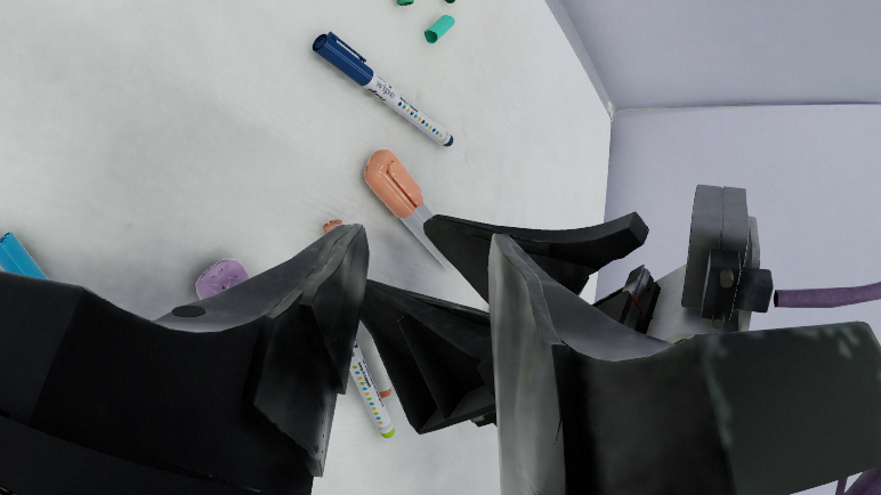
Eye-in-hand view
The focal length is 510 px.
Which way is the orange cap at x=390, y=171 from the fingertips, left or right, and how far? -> 2.7 centimeters to the left, more or less.
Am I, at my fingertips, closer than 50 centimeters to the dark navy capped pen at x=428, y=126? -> Yes.
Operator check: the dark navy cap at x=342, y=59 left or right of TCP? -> Left, that's it.
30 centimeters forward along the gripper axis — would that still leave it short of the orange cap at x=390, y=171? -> No.
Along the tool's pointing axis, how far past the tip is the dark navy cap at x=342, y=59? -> Around 15.3 centimeters forward.
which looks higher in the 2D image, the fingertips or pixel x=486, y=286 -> The fingertips are higher in the 2D image.
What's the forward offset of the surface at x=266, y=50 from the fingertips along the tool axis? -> About 13.0 centimeters.
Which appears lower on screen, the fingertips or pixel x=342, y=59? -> The fingertips are lower in the picture.
